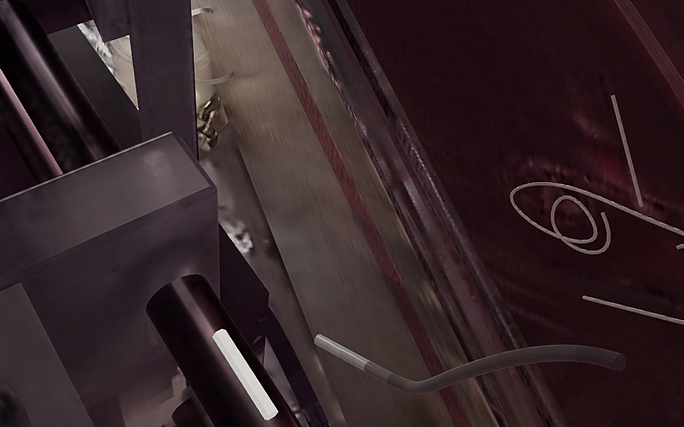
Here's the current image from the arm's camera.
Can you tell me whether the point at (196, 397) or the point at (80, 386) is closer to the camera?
the point at (80, 386)

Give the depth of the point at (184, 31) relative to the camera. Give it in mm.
approximately 499 mm

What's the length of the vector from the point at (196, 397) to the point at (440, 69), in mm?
approximately 446 mm

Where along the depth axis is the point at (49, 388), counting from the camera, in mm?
approximately 288 mm

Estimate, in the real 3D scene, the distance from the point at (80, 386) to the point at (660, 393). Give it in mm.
approximately 431 mm

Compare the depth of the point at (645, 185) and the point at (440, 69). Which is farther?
the point at (440, 69)

